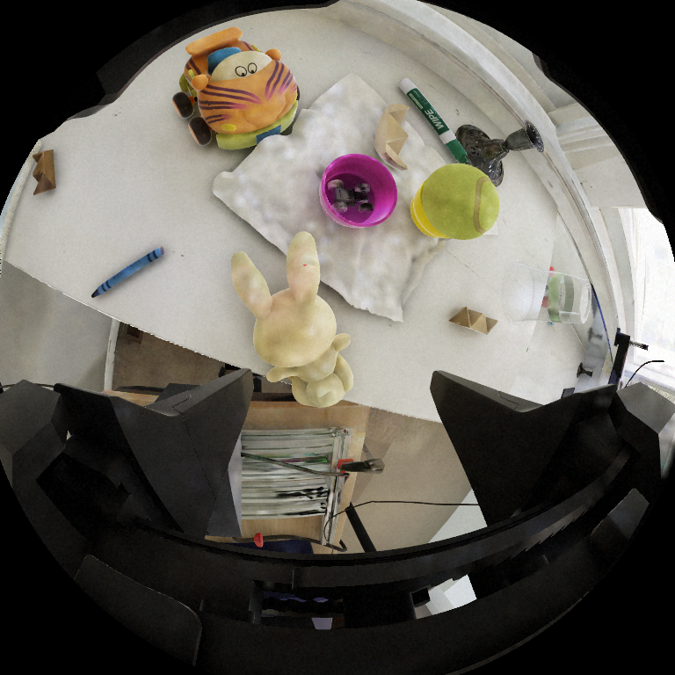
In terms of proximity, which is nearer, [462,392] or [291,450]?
[462,392]

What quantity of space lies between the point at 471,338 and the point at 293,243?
23.4 cm

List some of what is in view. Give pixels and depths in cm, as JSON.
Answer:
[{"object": "tiny toy buggy", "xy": [344, 202], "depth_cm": 16.5}, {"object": "green tennis ball", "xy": [444, 198], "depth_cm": 14.1}, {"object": "clear container", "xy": [521, 305], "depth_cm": 25.4}, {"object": "light brown angular block", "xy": [397, 137], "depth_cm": 16.1}, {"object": "yellow bunny toy", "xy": [320, 369], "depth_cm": 17.5}, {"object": "orange tiger toy car", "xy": [237, 93], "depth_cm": 10.0}]

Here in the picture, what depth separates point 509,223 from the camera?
0.256 metres

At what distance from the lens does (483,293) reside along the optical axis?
0.262 metres

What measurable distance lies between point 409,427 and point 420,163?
5.763 ft

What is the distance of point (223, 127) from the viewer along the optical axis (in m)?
0.119

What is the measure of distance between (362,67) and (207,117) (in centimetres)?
19.6

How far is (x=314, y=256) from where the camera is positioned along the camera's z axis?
0.152 m

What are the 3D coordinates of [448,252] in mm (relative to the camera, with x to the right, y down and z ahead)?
(118, -90, 235)

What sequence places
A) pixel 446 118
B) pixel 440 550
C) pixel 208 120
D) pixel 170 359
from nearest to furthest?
pixel 440 550 < pixel 208 120 < pixel 446 118 < pixel 170 359

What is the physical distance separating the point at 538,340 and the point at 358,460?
2.398 feet

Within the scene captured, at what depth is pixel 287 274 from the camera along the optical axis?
0.149 meters

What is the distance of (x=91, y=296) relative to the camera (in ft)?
0.450

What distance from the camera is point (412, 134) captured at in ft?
0.611

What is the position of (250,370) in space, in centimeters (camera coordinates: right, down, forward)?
(-3.8, 1.4, 10.1)

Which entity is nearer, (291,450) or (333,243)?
(333,243)

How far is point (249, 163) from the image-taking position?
5.83 inches
